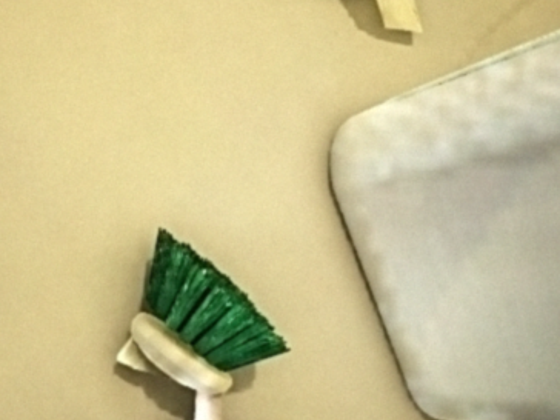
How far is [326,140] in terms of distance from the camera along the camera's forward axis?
267mm

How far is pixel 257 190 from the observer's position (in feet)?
0.76

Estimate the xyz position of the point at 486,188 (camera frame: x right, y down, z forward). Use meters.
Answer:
(0.076, -0.008, 0.211)

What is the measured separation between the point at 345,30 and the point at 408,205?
10.9cm

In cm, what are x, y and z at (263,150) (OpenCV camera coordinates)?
(-0.7, -2.6, 23.9)

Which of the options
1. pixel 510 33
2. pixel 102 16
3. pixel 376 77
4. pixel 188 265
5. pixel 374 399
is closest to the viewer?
pixel 188 265

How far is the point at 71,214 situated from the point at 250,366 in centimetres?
9.1

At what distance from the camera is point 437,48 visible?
1.149ft

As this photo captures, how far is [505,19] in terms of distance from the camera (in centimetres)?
42.0

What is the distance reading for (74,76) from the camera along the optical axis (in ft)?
0.61

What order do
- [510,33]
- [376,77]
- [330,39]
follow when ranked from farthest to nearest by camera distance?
[510,33] > [376,77] > [330,39]

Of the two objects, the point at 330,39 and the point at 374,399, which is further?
the point at 330,39

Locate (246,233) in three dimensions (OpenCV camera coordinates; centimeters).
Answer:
(-1.4, 1.0, 22.5)

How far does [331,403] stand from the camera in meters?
0.24

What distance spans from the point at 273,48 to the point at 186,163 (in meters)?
0.08

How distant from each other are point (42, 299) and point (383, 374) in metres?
0.17

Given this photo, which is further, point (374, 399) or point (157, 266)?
point (374, 399)

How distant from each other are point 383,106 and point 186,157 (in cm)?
9.6

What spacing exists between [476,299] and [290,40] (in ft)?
0.47

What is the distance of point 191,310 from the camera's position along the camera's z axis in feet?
0.53

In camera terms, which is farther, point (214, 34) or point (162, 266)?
point (214, 34)

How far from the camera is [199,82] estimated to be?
0.727 feet

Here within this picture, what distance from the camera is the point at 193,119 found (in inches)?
8.52
